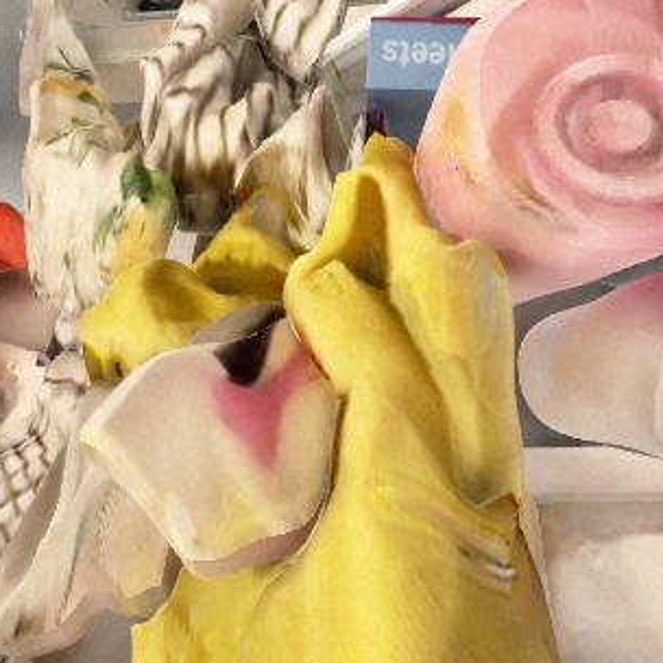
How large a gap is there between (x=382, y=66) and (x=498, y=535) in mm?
152

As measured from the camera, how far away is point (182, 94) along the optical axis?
0.769 feet

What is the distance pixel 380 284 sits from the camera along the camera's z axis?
0.155m

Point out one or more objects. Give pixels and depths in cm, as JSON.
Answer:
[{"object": "pink bottle", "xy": [493, 99], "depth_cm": 12.0}, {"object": "floral print cloth", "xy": [73, 158], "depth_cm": 25.3}]

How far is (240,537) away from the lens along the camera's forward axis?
0.443 feet

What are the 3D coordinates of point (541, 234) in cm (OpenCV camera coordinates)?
(4.1, -2.1, 12.0)

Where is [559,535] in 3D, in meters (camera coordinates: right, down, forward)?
(0.058, 0.049, 0.176)

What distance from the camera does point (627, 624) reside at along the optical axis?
0.173 meters

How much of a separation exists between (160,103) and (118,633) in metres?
0.286

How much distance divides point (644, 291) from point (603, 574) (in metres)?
0.073

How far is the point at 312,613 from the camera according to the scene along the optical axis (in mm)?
141

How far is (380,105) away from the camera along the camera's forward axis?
0.213m

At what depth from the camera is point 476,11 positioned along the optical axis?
13.10 inches

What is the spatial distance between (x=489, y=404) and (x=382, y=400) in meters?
0.028

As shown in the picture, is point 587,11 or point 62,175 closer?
point 587,11

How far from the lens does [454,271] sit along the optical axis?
0.428 feet
